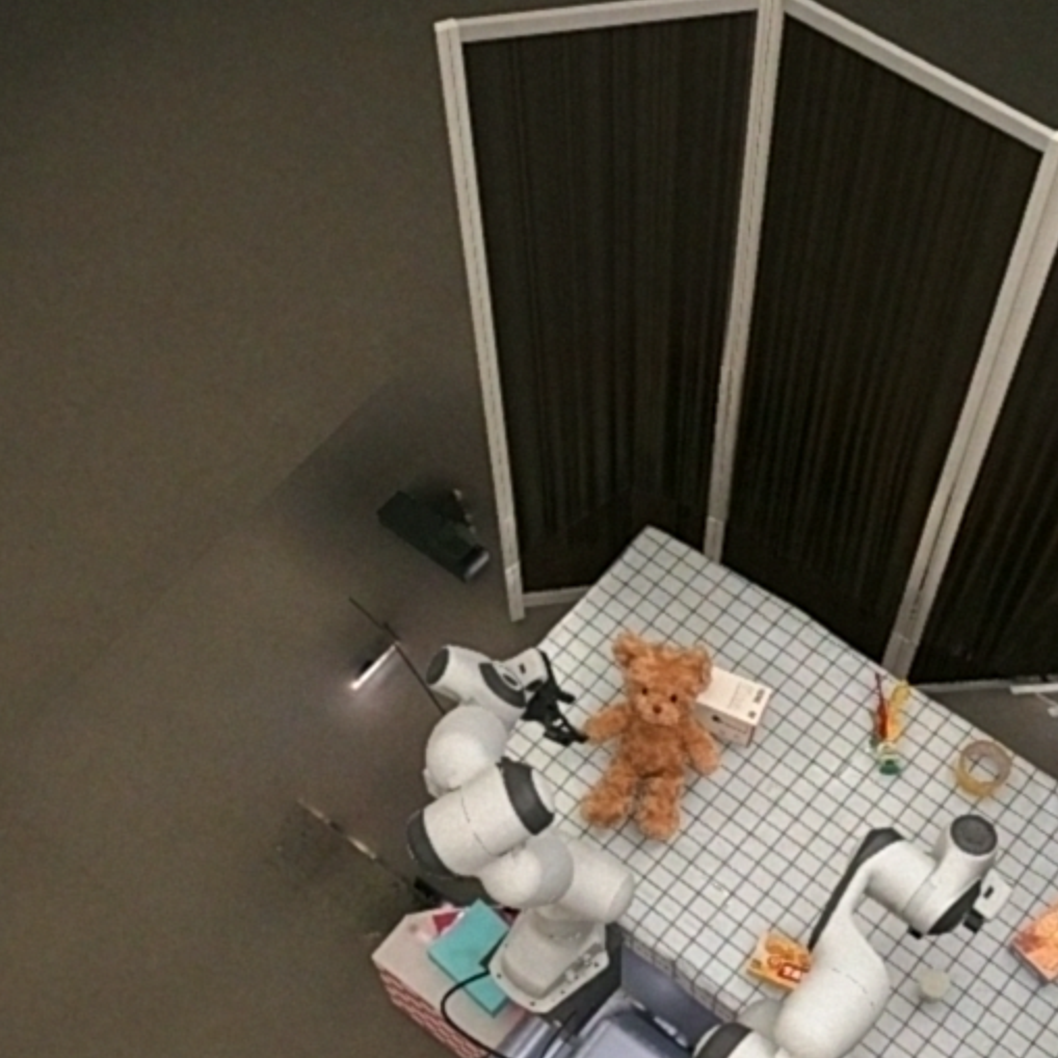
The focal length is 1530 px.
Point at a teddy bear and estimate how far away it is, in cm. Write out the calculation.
Location: (664, 689)
Endpoints: (636, 822), (671, 646)
Span in the image = √((671 − 636)² + (822 − 646)²) = 179 px
Actual span ≈ 32.7 cm
Depth = focal length × actual span ÷ span in the image = 1530 × 32.7 ÷ 179 = 279.5 cm
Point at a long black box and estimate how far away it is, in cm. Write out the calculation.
Location: (420, 520)
Endpoints: (385, 503), (480, 569)
Span in the image = √((480 − 385)² + (569 − 503)²) = 116 px
Actual span ≈ 31.5 cm
Depth = focal length × actual span ÷ span in the image = 1530 × 31.5 ÷ 116 = 415.5 cm
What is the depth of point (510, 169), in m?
2.59
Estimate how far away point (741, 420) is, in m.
3.27
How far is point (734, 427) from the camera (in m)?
3.29
